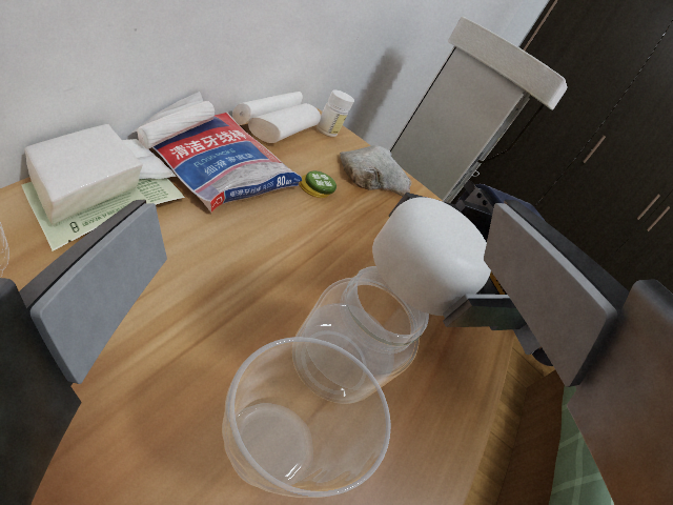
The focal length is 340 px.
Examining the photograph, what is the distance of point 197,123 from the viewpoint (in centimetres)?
35.4

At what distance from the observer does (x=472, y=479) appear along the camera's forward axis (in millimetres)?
229

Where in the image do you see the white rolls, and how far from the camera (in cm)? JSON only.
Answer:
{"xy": [276, 130], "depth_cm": 42.1}

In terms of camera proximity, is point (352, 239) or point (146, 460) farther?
point (352, 239)

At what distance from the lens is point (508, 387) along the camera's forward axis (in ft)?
4.56

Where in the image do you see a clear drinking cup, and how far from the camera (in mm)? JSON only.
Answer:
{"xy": [303, 395], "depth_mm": 199}

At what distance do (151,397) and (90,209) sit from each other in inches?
6.81

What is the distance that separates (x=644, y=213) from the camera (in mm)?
1246

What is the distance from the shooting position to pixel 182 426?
0.18 meters

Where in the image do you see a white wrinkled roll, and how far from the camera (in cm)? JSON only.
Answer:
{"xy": [163, 126], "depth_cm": 31.5}

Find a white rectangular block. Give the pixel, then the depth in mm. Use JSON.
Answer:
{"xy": [492, 46], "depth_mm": 517}

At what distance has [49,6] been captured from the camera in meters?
0.15

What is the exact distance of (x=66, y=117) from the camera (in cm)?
23.9

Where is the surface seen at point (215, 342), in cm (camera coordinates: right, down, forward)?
(-8.6, 6.4, 22.9)

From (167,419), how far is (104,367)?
53 mm

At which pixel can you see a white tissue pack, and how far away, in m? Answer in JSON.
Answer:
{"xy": [58, 182], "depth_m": 0.208}

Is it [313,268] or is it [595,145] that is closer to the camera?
[313,268]

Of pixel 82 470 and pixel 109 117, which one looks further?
pixel 109 117

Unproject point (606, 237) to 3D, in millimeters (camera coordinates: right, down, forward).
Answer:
(1420, -80, 1426)

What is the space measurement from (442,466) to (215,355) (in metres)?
0.20

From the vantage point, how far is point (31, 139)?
0.712ft

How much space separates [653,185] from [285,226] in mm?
1859
